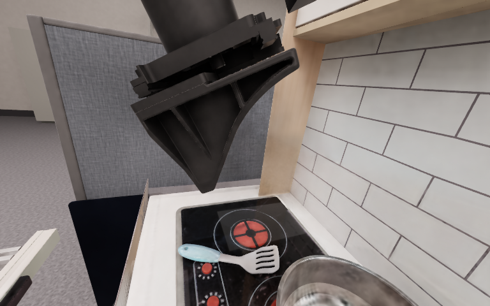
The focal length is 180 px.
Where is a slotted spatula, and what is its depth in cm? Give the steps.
Location: (215, 257)
Edges: (187, 258), (279, 260)
Span in the image = √((279 - 187)² + (260 - 258)²) = 92 px
Actual span ≈ 10.9 cm
Distance from the camera = focal length × actual span / span in the image = 180 × 10.9 / 92 = 21.3 cm
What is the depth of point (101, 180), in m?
0.37
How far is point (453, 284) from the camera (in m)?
0.16
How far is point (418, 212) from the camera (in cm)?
18.4
